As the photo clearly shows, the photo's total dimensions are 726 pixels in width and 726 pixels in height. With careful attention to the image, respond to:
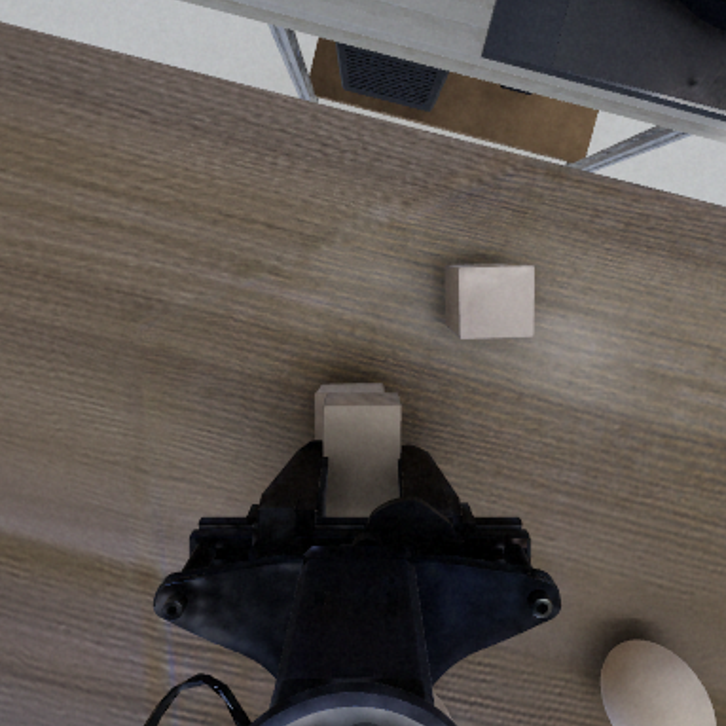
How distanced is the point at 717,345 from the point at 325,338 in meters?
0.186

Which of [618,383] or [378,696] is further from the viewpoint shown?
[618,383]

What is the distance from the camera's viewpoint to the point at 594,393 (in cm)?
20.7

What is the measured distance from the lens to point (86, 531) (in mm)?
232

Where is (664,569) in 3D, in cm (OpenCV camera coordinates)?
(14.9, 8.8, 23.2)

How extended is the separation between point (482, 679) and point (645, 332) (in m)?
0.187

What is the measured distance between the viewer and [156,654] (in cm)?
24.9

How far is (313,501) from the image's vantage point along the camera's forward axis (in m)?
0.142

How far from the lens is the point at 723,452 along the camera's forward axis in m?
0.215

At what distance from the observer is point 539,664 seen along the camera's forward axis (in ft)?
0.811

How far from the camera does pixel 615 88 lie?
0.158m

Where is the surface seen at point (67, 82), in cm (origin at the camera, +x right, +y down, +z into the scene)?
(-13.3, -13.4, 17.0)

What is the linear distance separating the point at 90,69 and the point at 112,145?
35mm

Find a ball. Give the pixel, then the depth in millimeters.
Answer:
[671, 711], 206 millimeters

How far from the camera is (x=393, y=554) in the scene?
12.2 cm

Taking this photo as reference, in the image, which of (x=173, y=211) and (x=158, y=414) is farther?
(x=158, y=414)

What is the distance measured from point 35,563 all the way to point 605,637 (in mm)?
279
